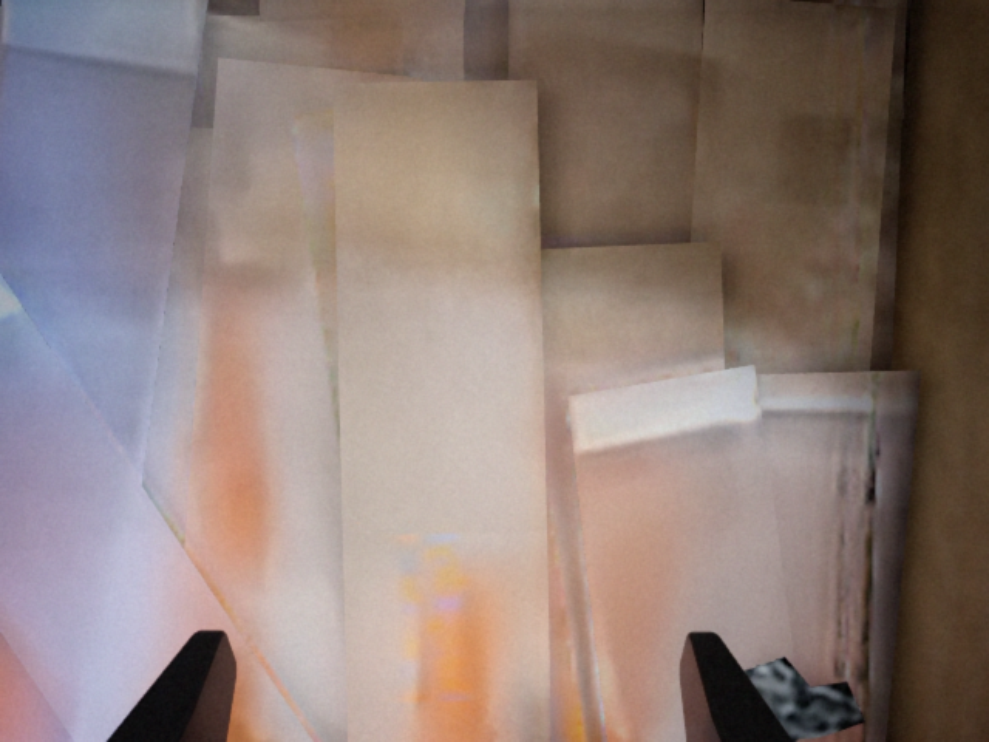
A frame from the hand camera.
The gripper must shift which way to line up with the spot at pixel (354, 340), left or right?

Left.

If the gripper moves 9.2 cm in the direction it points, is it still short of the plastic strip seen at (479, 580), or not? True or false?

False.

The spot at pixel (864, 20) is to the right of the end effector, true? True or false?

True.

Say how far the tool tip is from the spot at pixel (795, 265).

12.9 cm.

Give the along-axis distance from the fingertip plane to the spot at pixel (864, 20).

13.8 cm.

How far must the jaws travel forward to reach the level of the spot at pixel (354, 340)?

8.1 cm.

